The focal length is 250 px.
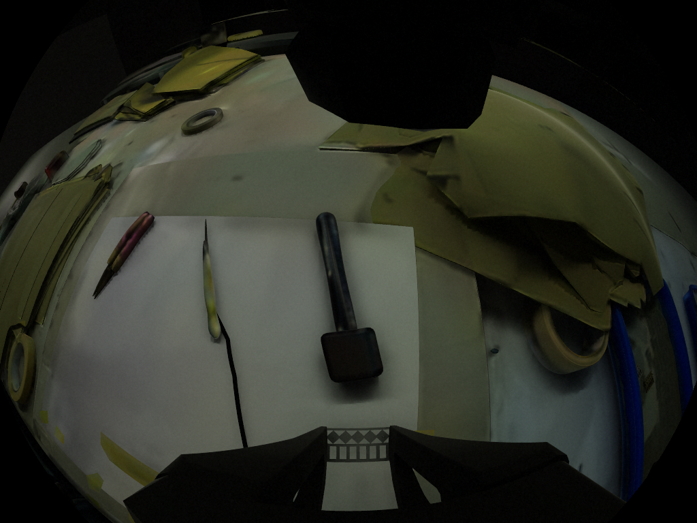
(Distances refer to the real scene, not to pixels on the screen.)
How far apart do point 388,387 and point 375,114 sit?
0.480 feet

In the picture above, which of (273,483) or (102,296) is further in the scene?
(102,296)

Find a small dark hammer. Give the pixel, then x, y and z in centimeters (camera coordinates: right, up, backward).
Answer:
[344,357], at (-0.2, -5.1, -12.7)

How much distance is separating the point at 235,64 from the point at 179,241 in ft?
2.27

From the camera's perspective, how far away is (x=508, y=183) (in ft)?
0.60

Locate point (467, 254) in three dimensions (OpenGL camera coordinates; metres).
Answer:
(0.094, 0.006, -0.184)

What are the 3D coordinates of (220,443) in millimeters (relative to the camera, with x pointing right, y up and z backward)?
(-78, -111, -113)

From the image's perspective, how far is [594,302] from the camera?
149 millimetres

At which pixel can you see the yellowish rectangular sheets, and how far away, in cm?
(79, 206), 25.8 cm

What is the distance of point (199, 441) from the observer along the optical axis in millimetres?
111

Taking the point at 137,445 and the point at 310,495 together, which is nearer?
the point at 310,495

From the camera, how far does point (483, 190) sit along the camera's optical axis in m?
0.19

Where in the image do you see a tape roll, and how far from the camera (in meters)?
[536, 327], 0.162 meters

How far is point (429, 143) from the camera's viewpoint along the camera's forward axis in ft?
0.82

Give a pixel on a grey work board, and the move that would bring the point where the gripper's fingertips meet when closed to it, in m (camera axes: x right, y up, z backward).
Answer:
(324, 173), offset (-0.028, 0.161, -0.144)

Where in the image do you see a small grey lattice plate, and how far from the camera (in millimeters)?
(348, 436), 92 millimeters

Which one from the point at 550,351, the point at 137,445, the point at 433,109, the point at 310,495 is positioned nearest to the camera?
the point at 433,109

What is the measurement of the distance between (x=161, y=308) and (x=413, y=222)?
21.5cm

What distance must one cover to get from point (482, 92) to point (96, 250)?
34.9 cm

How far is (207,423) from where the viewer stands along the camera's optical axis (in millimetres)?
118

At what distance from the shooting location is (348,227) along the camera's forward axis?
7.77 inches

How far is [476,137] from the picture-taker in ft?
0.68
